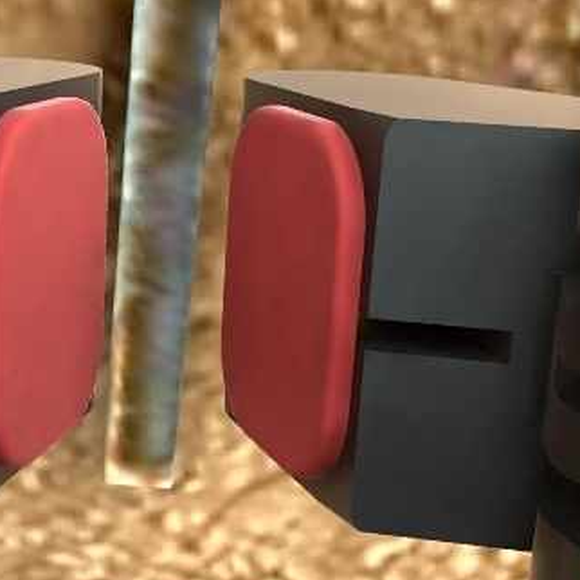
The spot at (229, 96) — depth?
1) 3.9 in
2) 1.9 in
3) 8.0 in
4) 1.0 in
3) 8.0 in
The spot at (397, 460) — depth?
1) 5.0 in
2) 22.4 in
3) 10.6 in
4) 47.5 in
1) 5.0 in
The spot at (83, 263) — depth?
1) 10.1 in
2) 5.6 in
2) 5.6 in
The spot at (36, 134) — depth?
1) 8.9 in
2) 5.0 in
2) 5.0 in
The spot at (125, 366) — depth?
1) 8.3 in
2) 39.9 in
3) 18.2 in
1) 8.3 in
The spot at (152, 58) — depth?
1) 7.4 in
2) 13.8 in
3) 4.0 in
1) 7.4 in
